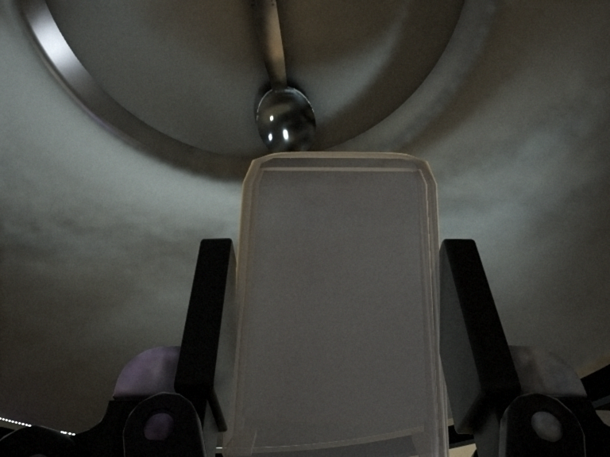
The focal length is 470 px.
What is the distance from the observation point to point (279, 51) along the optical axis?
0.718 feet

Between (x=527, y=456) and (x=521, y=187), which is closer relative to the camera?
(x=527, y=456)

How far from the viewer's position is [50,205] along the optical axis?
0.199m

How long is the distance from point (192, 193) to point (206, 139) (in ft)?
0.104

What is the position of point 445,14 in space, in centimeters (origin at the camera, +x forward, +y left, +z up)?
(21.9, -6.5, 9.9)

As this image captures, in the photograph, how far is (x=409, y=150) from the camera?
0.252 meters

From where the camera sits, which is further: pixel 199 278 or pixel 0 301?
pixel 0 301

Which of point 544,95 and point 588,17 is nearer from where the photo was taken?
point 588,17

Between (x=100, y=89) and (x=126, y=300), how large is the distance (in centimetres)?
11.0

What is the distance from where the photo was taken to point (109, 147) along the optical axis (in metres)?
0.243

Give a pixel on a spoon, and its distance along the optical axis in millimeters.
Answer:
[291, 130], 261 millimeters

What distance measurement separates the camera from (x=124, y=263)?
215 millimetres

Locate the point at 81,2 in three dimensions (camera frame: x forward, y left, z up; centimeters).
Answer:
(20.7, 9.8, 9.9)

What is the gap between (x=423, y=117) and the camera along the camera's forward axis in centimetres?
25.1

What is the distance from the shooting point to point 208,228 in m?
0.252

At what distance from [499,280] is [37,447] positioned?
0.157 m

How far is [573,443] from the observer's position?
74mm

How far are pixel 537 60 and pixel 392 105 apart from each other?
0.291 ft
